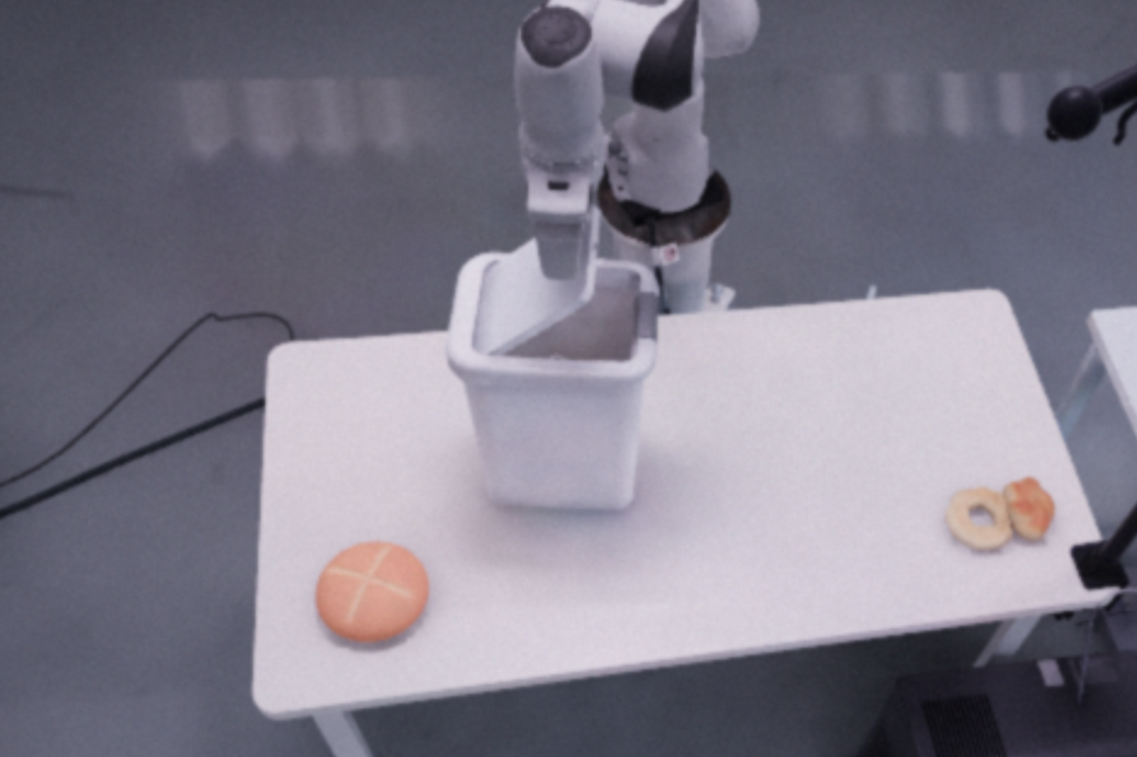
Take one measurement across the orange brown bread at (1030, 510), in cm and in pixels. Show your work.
Real size ≈ 9.9 cm
Edges: (1024, 477), (1037, 540)
Size in the image = √((1037 − 1024)² + (540 − 477)²) = 64 px
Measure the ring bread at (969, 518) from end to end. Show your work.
Real size ≈ 9.4 cm
Edges: (945, 518), (1007, 518)
Size in the image = 1007 − 945 = 62 px
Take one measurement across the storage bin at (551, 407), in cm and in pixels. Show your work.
Real size ≈ 25.1 cm
Edges: (445, 351), (654, 359)
Size in the image = √((654 − 445)² + (359 − 351)²) = 209 px
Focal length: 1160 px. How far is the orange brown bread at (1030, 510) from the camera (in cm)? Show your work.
Depth = focal length × real size ÷ size in the image = 1160 × 9.9 ÷ 64 = 179.4 cm
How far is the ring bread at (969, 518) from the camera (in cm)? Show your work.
Depth = focal length × real size ÷ size in the image = 1160 × 9.4 ÷ 62 = 175.9 cm
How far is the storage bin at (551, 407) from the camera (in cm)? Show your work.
Depth = focal length × real size ÷ size in the image = 1160 × 25.1 ÷ 209 = 139.3 cm
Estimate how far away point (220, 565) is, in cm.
242.4
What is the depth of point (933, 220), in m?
3.145
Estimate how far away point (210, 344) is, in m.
2.724
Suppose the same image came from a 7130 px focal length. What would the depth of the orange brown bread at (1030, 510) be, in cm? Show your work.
Depth = focal length × real size ÷ size in the image = 7130 × 9.9 ÷ 64 = 1102.9 cm
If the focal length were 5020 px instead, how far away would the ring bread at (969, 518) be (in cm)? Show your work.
Depth = focal length × real size ÷ size in the image = 5020 × 9.4 ÷ 62 = 761.1 cm
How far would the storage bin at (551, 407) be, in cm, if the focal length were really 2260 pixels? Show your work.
Depth = focal length × real size ÷ size in the image = 2260 × 25.1 ÷ 209 = 271.4 cm
